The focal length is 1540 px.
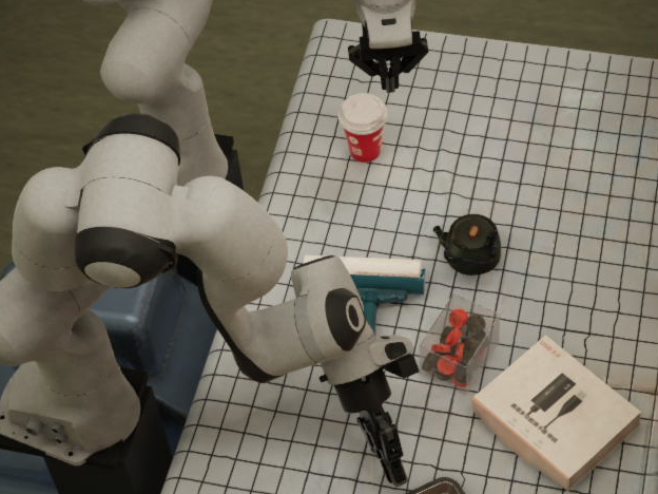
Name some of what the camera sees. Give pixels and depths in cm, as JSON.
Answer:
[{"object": "green teapot", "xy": [456, 258], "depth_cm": 244.7}, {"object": "dark green lid", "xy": [472, 235], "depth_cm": 248.9}, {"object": "red paper cup", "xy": [366, 143], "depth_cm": 262.9}, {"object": "clear plastic box", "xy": [466, 343], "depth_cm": 234.2}, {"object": "white cardboard box", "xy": [576, 435], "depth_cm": 227.3}]

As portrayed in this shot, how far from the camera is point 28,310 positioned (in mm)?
2054

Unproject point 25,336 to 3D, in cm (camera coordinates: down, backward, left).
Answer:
(11.9, -205.4, 40.5)

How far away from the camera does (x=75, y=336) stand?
216.8 cm

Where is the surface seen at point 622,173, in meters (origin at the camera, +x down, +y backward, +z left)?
(-0.125, -2.627, -0.502)

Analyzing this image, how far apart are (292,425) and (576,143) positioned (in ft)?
2.41

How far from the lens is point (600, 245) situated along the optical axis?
8.327 feet

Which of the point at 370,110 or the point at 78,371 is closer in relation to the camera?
the point at 78,371

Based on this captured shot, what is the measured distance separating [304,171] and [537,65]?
0.48 metres

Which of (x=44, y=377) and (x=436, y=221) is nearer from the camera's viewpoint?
(x=44, y=377)

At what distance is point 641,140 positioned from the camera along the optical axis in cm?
266.6

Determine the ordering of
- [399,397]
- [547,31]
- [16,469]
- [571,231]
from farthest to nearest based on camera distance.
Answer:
1. [547,31]
2. [16,469]
3. [571,231]
4. [399,397]

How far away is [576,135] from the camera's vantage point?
8.812 ft

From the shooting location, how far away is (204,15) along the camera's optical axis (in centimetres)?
242.9

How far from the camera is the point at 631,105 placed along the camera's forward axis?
2.72 m

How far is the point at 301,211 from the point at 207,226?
31.68 inches

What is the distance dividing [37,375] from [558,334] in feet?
2.67

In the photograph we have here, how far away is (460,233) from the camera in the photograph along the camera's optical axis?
250.2 centimetres
